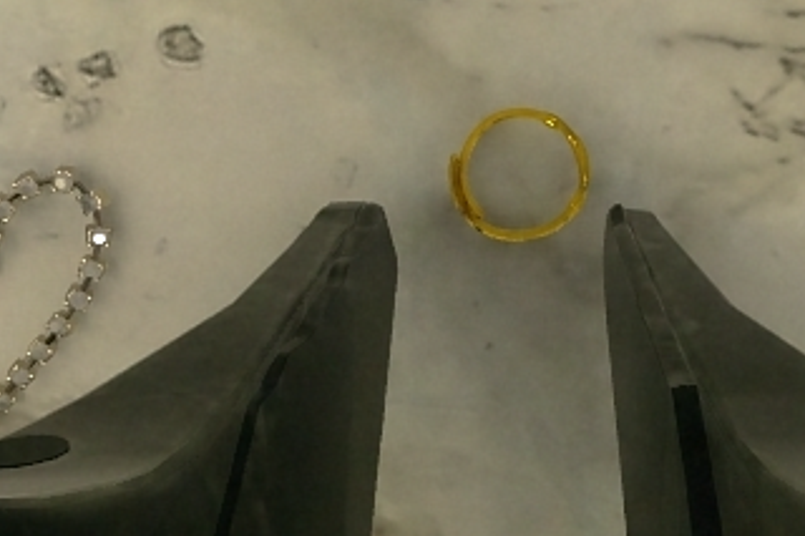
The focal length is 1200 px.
> I'm about to grab the gold ring. How wide is it? Report lengths in cm.
2.0
